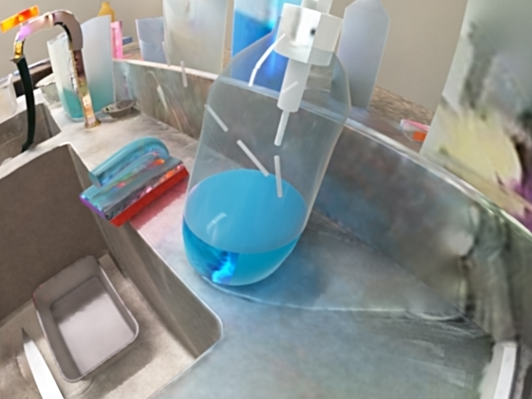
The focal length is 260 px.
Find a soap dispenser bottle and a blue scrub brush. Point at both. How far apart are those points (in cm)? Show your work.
Soap dispenser bottle: at (293, 119), depth ≈ 10.9 cm
Blue scrub brush: at (110, 199), depth ≈ 22.8 cm
Gap across the image ≈ 16.0 cm
Depth gap = 22.8 - 10.9 = 11.9 cm
Total distance = sqrt(gap across the image^2 + depth gap^2) = sqrt(16.0^2 + 11.9^2) = 19.9 cm
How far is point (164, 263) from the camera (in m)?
0.222
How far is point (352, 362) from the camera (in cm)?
17.2
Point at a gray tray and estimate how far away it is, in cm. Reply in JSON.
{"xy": [94, 330], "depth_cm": 44.1}
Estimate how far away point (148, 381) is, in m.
0.396
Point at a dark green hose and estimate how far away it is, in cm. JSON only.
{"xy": [22, 68], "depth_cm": 22.7}
